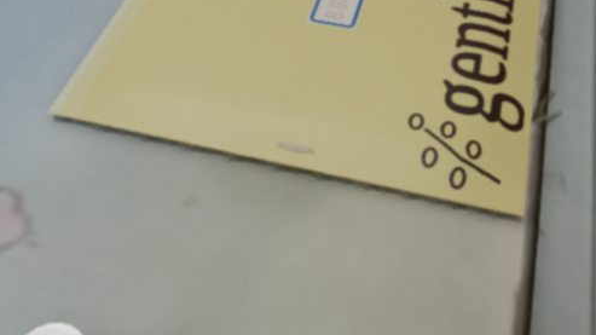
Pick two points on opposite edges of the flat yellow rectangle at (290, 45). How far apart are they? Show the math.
True span ≈ 19.6 cm
Edge pixels: (119, 8), (532, 98)
Apparent span = √((532 − 119)² + (98 − 8)²) = 423 px
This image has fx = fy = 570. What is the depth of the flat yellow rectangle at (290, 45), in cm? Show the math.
Distance = focal length × true span ÷ apparent span = 570 × 19.6 ÷ 423 = 26.4 cm
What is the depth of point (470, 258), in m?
0.21
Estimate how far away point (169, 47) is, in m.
0.26
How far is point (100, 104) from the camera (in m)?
0.24
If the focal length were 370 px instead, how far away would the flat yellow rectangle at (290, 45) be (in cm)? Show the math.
Distance = focal length × true span ÷ apparent span = 370 × 19.6 ÷ 423 = 17.1 cm
